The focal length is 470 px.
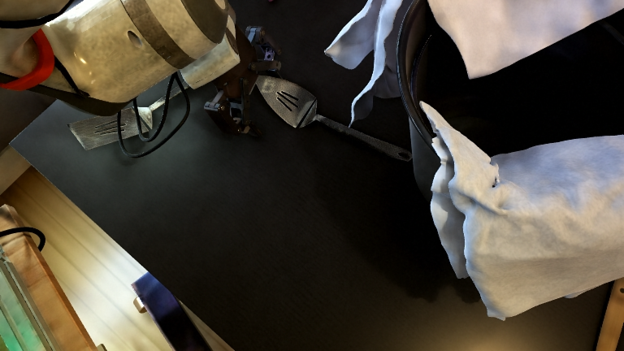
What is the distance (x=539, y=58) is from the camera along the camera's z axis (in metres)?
0.560

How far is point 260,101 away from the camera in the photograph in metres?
0.717

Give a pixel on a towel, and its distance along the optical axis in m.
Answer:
[549, 205], 0.357 m

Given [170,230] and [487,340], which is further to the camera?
[170,230]

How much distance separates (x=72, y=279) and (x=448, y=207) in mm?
1335

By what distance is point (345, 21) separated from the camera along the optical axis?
0.759 m

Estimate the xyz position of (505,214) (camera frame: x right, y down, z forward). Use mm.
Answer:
(150, 31, 361)

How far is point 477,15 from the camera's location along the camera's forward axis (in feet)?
1.546

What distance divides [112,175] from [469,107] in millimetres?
530

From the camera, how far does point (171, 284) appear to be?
0.630m

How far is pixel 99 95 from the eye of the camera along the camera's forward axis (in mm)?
427

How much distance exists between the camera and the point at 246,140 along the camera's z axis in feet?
2.285

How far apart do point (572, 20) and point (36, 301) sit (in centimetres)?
73.9

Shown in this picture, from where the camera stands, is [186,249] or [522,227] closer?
[522,227]

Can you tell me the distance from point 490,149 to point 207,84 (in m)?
0.437

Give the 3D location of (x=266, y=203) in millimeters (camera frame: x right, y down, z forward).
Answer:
(-64, 40, 662)

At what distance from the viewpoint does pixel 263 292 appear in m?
0.621

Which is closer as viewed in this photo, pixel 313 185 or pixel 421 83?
pixel 421 83
